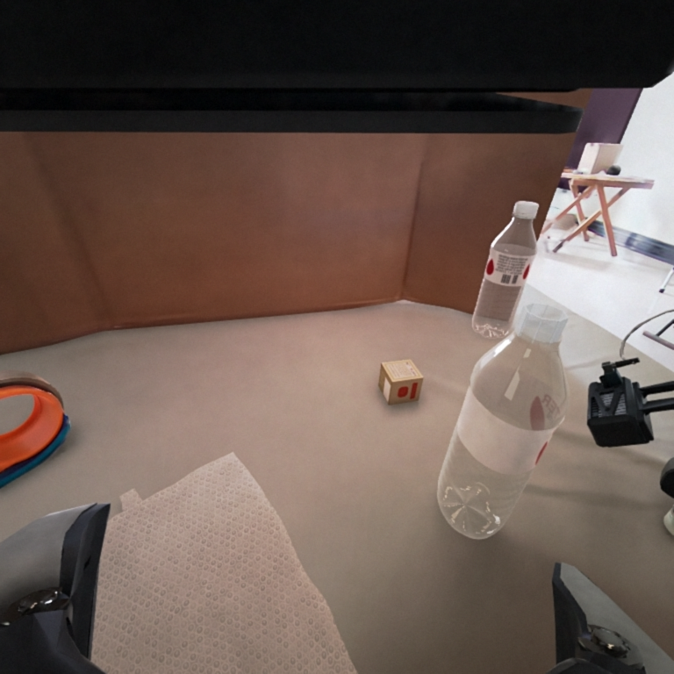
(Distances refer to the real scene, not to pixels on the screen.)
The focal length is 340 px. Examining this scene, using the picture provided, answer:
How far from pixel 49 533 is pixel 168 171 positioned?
0.537 meters

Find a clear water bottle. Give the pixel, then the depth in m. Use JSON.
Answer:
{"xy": [511, 447], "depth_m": 0.234}

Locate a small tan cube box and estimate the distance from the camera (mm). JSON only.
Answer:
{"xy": [393, 376], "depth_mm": 444}

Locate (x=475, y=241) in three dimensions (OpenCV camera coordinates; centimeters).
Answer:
(25.4, -17.5, 61.6)

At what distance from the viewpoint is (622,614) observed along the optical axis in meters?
0.074

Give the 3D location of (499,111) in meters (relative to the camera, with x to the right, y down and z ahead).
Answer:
(0.009, -0.012, 0.018)

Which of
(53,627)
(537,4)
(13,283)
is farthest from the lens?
(13,283)

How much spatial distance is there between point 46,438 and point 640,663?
48.2cm

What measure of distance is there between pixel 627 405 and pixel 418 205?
462mm

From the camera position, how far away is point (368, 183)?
57.0cm

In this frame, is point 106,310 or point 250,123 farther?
point 106,310

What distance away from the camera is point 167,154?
1.567ft

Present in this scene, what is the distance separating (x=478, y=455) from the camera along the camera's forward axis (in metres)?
0.255

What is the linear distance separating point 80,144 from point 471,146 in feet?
1.887

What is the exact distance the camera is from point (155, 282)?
0.567 metres

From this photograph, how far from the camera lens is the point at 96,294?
1.820 feet

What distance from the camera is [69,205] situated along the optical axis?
0.482m

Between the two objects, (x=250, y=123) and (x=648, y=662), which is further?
(x=648, y=662)

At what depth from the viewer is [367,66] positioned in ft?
0.046

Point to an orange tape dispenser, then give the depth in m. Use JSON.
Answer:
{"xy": [18, 455], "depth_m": 0.348}
